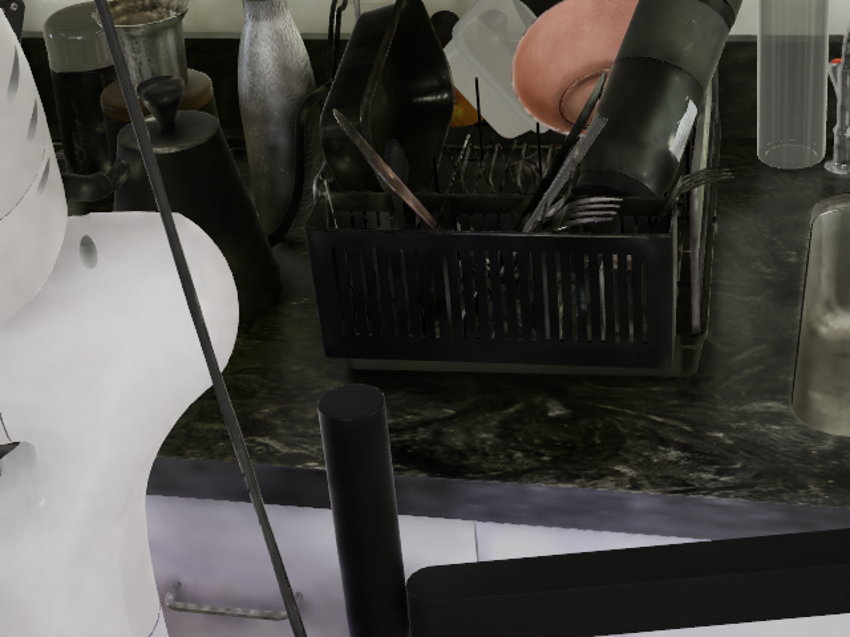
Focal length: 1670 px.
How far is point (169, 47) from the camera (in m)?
1.531
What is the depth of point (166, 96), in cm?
135.4
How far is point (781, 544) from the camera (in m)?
0.675
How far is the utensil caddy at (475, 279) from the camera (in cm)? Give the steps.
Physical size ≈ 26.3 cm
Edges: (312, 277), (675, 282)
Size in pixels = √((675 - 312)² + (282 - 277)²) = 363 px
Distance from the camera = focal length · physical size / size in pixels = 1670 · 26.3 / 363 = 121.0 cm
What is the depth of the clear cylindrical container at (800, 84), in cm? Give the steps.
Physical size ≈ 6.4 cm
Edges: (757, 84), (827, 84)
Size in pixels = 827 - 757 = 70 px
Distance from the camera = focal length · physical size / size in pixels = 1670 · 6.4 / 70 = 152.7 cm
